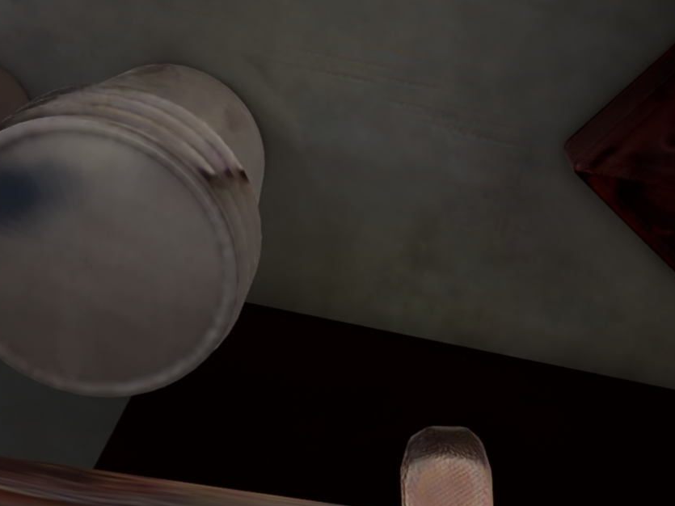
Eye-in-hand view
Operator: Say the depth of point x=472, y=328.
A. 122.9 cm
B. 230.3 cm
Robot: A
Operator: What's the camera depth reading for point x=457, y=419?
A. 67.0 cm
B. 108.8 cm
C. 41.3 cm
Robot: B
Operator: Give me the direct distance from point x=644, y=130 to point x=618, y=379.
A. 9.3 cm
B. 36.4 cm
C. 18.4 cm
Robot: B
Operator: Given point x=644, y=130 and point x=618, y=379, return the one closer to the camera.
A. point x=618, y=379
B. point x=644, y=130
Robot: B
Operator: Is point x=123, y=57 nearer than 180 cm to the camera or not?
A. No
B. Yes
Robot: B
